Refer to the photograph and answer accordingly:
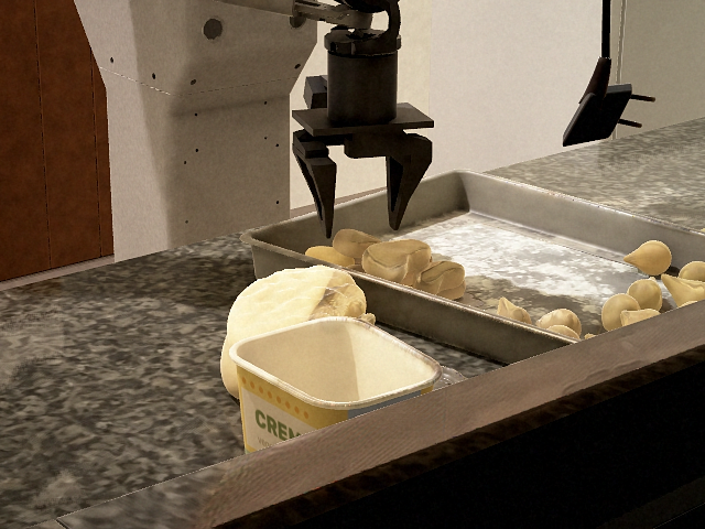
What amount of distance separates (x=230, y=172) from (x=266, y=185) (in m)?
0.06

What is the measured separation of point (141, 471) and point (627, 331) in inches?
12.94

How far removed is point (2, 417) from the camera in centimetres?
103.5

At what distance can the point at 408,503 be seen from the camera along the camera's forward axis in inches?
31.08

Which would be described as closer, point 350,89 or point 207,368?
point 207,368

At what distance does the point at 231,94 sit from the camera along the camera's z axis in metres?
1.82

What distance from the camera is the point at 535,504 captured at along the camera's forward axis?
0.86 meters

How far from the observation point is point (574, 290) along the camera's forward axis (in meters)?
1.27

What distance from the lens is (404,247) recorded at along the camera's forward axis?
1.23 meters

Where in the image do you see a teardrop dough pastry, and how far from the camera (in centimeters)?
(650,258), 129.2 centimeters

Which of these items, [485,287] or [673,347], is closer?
[673,347]

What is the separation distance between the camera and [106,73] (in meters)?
1.90

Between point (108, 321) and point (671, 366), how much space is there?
1.566ft

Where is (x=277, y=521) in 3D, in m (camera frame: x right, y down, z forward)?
(-0.037, 0.128, 0.744)

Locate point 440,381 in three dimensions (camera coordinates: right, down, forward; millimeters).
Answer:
(64, 85, 1090)

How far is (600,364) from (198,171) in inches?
39.07

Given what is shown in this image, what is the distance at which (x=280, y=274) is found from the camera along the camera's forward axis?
116.3 cm

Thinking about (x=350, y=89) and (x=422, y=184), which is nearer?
(x=350, y=89)
